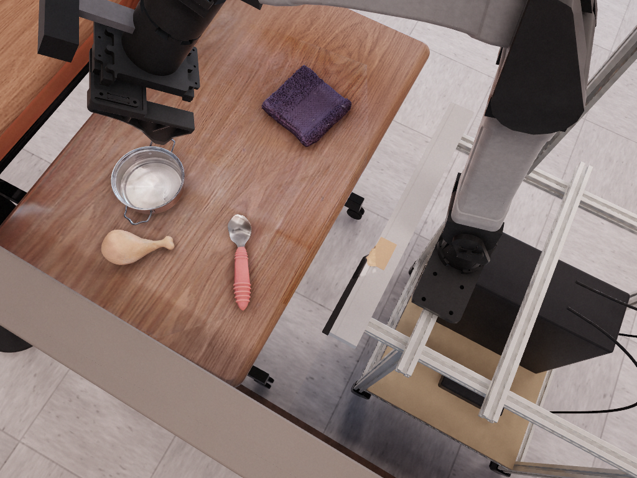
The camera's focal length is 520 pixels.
The range from the camera to the spoon located at column 237, row 233 is 73.3 cm.
From the lens, the light orange chicken leg located at column 122, row 248 is about 68.0 cm away.
The point at column 38, row 140 appears at a camera distance of 146.8 cm.
The purple folded cloth located at column 308, row 109 sits 79.8 cm from the camera.
